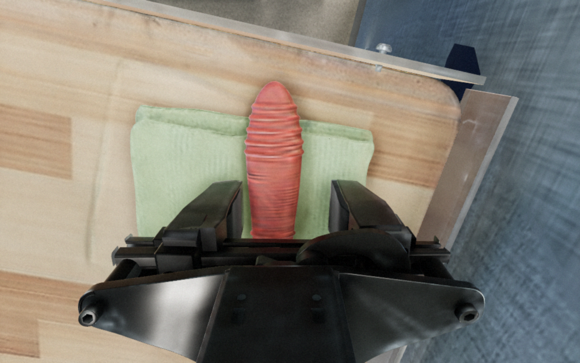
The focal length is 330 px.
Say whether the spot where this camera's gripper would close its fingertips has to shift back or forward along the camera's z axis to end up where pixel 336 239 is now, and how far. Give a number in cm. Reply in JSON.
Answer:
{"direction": "back", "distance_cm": 5.8}

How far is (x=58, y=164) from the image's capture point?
0.155 m

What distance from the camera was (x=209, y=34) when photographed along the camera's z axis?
13.7cm

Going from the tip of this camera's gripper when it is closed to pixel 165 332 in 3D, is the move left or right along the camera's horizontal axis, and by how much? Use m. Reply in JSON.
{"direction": "left", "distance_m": 0.030}

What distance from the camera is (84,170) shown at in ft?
0.512

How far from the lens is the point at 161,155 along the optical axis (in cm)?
14.5

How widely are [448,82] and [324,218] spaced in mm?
144

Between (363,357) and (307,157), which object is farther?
(307,157)

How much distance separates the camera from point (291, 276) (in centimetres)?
7.7

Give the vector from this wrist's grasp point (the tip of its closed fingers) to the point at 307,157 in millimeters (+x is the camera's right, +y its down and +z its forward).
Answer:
(10, -20, 4)

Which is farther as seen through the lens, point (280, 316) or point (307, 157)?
point (307, 157)

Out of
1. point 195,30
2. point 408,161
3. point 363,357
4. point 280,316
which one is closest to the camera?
point 280,316

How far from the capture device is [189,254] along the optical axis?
0.091m

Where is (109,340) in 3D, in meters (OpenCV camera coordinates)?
(-0.105, 0.092, 0.192)

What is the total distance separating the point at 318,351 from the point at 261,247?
0.170 feet

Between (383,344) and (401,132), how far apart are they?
3.77 inches

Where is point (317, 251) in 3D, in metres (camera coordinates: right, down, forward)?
(0.007, 0.018, 0.087)

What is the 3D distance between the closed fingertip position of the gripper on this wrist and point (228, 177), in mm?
28

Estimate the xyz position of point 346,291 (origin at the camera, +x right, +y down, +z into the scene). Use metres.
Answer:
(0.014, 0.027, 0.081)

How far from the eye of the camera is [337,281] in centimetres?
7.8

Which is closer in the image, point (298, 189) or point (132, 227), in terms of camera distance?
point (298, 189)

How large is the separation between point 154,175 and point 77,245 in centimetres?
6.4

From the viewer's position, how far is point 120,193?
0.526 ft

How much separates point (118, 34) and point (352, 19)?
0.552 m

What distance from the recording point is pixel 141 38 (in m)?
0.137

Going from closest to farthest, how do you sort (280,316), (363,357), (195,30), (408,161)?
(280,316) → (363,357) → (195,30) → (408,161)

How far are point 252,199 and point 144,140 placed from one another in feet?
0.173
